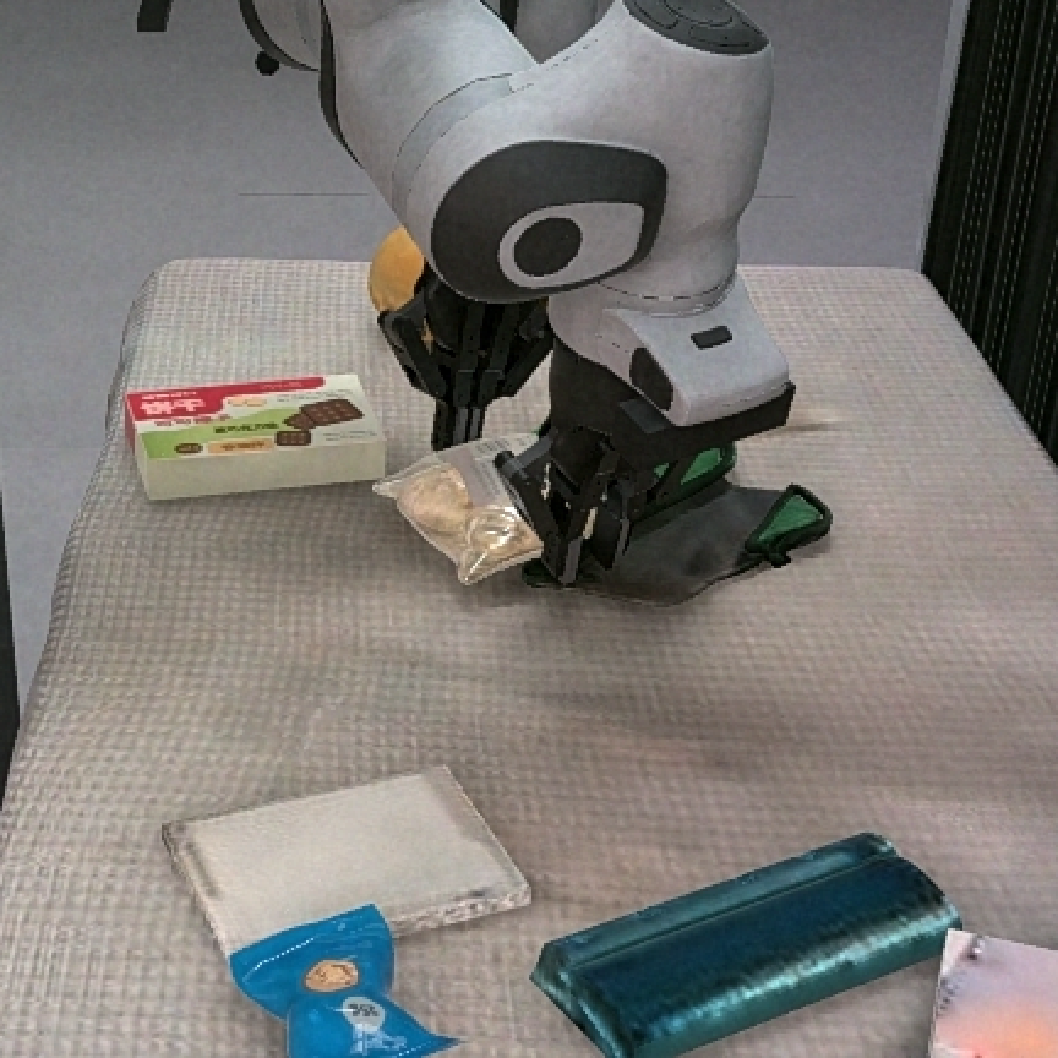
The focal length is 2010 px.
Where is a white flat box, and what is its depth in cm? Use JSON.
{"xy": [319, 873], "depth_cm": 90.2}
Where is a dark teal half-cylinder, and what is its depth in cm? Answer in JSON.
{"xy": [760, 946], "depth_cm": 83.8}
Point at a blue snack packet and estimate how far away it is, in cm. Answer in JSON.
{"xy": [329, 988], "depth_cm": 79.5}
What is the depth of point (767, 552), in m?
1.158
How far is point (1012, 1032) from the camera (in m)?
0.783
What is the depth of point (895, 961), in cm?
85.2
